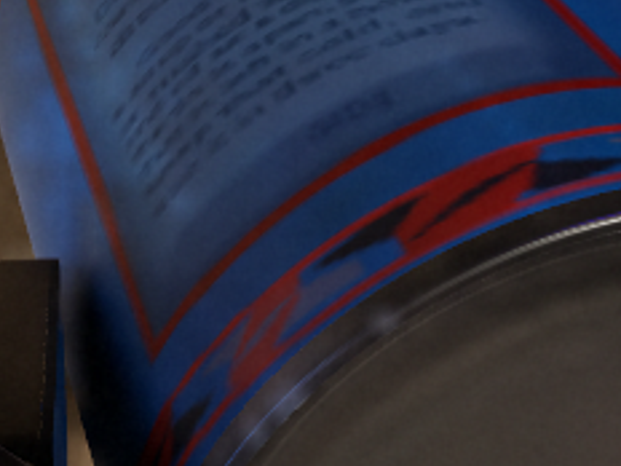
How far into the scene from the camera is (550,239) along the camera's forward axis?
0.114 m

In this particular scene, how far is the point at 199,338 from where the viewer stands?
12.8 centimetres

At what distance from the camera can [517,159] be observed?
12.3 cm

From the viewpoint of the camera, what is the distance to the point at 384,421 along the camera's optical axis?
125 mm

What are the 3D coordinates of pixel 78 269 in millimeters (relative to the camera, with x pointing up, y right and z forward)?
(-3, -22, 155)

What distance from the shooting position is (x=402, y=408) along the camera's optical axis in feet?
0.408

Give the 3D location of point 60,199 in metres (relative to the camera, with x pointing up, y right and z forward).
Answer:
(0.003, -0.025, 0.164)

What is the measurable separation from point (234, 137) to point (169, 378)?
0.88 inches

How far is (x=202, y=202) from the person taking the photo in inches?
5.40

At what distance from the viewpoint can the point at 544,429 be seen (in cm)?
13.1

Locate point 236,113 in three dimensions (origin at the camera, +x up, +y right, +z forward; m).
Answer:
(0.010, -0.006, 0.141)

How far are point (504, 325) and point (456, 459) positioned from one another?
13 mm

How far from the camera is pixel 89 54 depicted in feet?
0.549

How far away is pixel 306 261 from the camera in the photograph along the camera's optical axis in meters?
0.123
